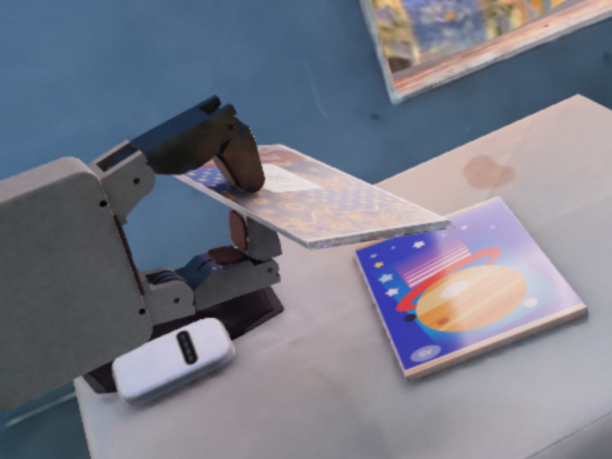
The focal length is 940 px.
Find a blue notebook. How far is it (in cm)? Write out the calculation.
Position in the image: (417, 306)
Endpoints: (379, 315), (543, 253)
Span in pixels = sqrt((543 - 379)^2 + (315 - 253)^2) = 175 px
True span ≈ 16.3 cm
Distance from the camera = focal length * true span / span in pixels = 940 * 16.3 / 175 = 87.6 cm
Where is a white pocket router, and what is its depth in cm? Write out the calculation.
Position in the image: (154, 371)
Endpoints: (116, 387), (228, 333)
Span in pixels = sqrt((228 - 116)^2 + (387 - 333)^2) = 124 px
True span ≈ 10.8 cm
Distance from the camera = focal length * true span / span in pixels = 940 * 10.8 / 124 = 81.9 cm
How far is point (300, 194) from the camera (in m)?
0.767
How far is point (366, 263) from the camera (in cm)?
93.9
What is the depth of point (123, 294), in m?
0.706
